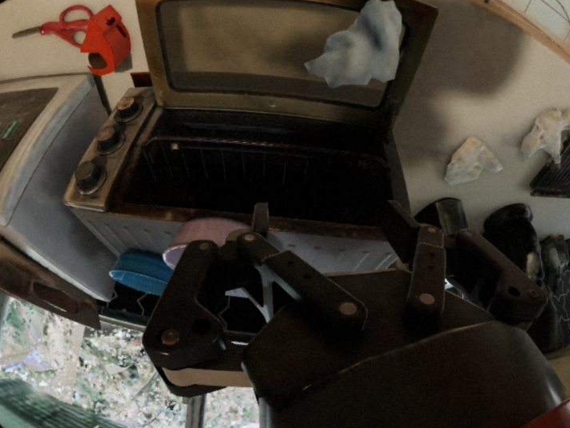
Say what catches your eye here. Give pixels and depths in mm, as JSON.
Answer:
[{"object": "oven rack", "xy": [381, 161], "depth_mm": 326}, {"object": "brown wooden panel", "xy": [25, 272], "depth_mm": 299}, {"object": "crumpled cloth", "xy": [367, 46], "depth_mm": 264}, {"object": "red-handled scissors", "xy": [61, 29], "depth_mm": 286}]

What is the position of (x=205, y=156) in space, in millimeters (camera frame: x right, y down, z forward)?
(-138, -98, 471)

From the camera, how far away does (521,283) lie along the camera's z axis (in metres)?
0.081

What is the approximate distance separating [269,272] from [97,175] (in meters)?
0.290

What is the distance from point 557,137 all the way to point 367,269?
0.490 metres

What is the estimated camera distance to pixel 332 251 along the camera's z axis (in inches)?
12.60

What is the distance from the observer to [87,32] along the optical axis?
0.265 m

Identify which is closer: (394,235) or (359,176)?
(394,235)

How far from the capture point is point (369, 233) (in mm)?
292

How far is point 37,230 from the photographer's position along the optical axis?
0.295 meters

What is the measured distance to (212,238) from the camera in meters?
0.233

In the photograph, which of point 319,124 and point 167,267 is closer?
point 167,267

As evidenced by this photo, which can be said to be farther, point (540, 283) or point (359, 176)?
point (540, 283)

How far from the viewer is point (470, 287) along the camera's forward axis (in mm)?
114

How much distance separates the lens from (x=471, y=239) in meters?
0.113

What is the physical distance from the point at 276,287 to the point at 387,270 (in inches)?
1.69

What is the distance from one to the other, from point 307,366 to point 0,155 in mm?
453

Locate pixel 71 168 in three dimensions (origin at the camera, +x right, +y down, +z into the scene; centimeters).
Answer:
(-34.3, -7.2, 36.3)
